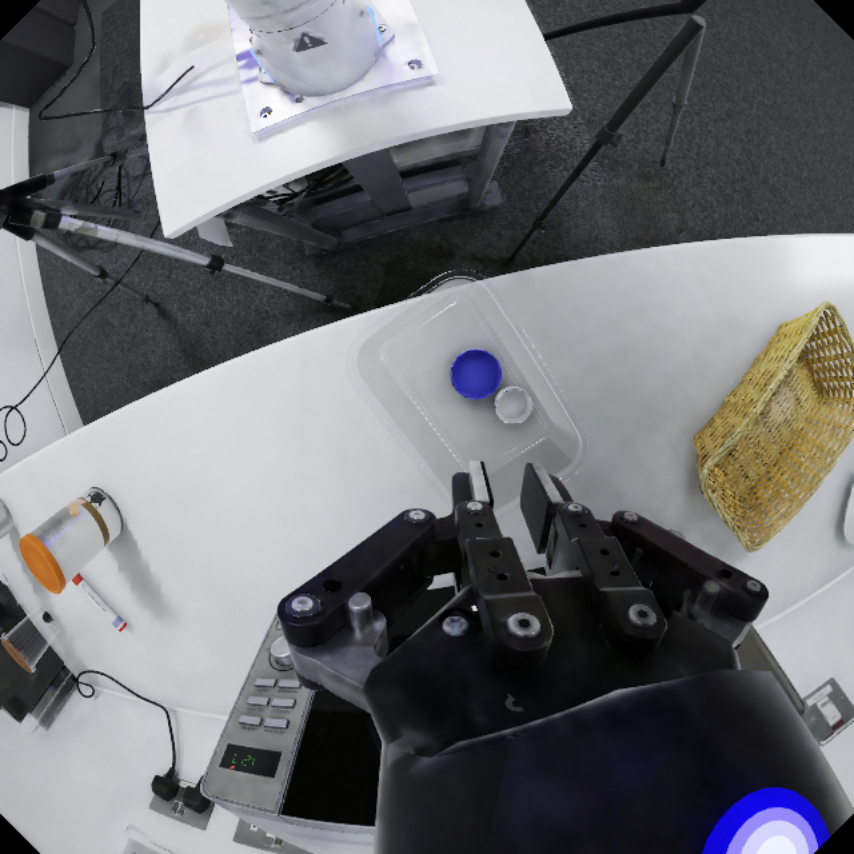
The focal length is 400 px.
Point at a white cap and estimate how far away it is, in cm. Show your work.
Position in the image: (513, 408)
Edges: (495, 405), (532, 405)
Apparent size = 532 − 495 = 37 px
True size ≈ 3.1 cm
Depth = focal length × true size ÷ apparent size = 400 × 3.1 ÷ 37 = 33.5 cm
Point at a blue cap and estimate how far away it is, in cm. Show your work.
Position in the image: (466, 372)
Edges: (450, 373), (501, 373)
Apparent size = 501 − 450 = 51 px
True size ≈ 4.1 cm
Depth = focal length × true size ÷ apparent size = 400 × 4.1 ÷ 51 = 32.2 cm
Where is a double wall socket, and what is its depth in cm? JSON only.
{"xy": [183, 783], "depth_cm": 39.2}
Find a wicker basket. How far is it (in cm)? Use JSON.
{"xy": [758, 391], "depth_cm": 26.0}
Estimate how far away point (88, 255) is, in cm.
110.0
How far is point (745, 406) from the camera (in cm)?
26.8
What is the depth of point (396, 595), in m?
0.102
